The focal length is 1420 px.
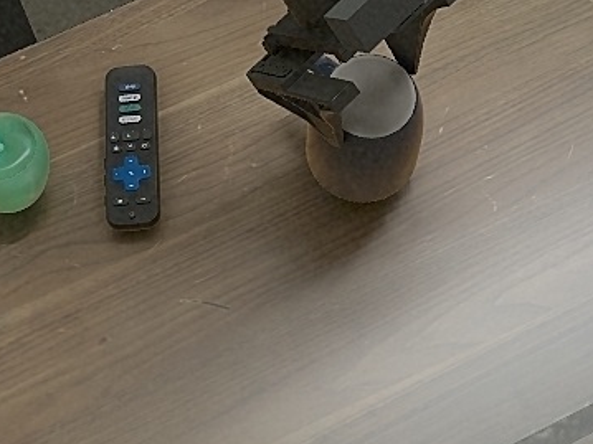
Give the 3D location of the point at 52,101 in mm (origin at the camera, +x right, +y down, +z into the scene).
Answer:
(-196, -97, 1132)

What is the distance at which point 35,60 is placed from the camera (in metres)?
1.150

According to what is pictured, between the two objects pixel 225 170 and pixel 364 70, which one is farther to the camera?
pixel 225 170

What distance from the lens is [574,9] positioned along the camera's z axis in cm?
113.8

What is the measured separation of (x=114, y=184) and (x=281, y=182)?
127 millimetres

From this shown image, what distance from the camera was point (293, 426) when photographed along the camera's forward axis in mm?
1007

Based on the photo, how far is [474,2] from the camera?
3.761 feet

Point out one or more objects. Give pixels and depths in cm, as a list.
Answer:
- black tv remote (141, 118): 109.5 cm
- green apple (12, 149): 103.5 cm

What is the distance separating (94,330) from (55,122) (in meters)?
0.182

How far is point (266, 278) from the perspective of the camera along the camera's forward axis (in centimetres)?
105.5

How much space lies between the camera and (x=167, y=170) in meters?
1.099

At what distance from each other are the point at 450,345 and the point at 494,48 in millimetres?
250

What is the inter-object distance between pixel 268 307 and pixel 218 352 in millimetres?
49

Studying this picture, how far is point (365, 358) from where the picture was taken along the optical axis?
3.361ft

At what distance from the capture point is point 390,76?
98.6 cm

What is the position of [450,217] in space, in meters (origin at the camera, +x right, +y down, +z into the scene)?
(0.113, -0.004, 1.067)

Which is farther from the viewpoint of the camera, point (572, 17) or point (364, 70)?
point (572, 17)
